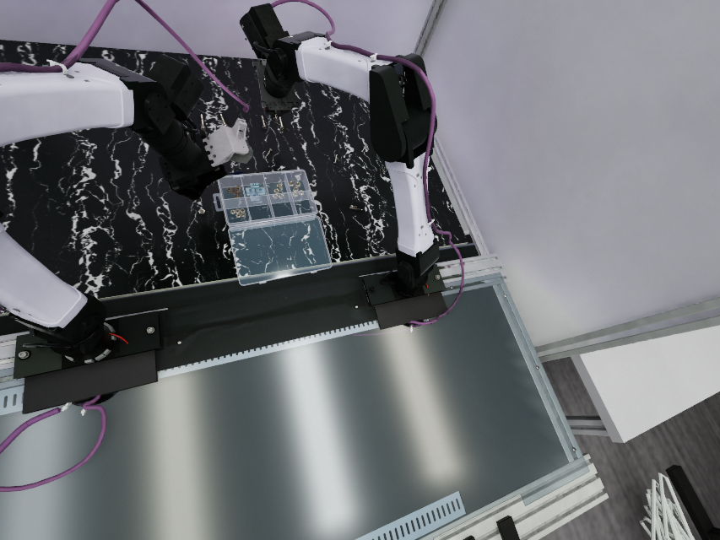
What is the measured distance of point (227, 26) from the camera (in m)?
0.903

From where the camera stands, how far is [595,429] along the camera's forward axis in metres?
0.845

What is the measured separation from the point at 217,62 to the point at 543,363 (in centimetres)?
190.5

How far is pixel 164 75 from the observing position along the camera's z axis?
0.475 metres

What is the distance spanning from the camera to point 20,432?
50.7cm

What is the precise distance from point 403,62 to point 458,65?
2.183 feet

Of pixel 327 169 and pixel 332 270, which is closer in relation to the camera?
pixel 332 270

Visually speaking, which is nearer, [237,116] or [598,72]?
[598,72]

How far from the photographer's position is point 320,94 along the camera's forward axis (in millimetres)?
986

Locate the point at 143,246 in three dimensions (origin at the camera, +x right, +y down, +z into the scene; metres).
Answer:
(-0.445, -0.049, 0.677)

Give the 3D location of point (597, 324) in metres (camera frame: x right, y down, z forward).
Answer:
(0.509, 0.116, 0.667)

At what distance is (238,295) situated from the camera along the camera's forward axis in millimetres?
678

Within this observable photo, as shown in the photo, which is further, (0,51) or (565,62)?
(0,51)

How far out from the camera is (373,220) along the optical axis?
33.11 inches

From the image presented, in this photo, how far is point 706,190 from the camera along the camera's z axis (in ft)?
1.562

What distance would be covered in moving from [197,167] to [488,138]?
0.742 m

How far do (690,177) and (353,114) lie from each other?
2.657ft
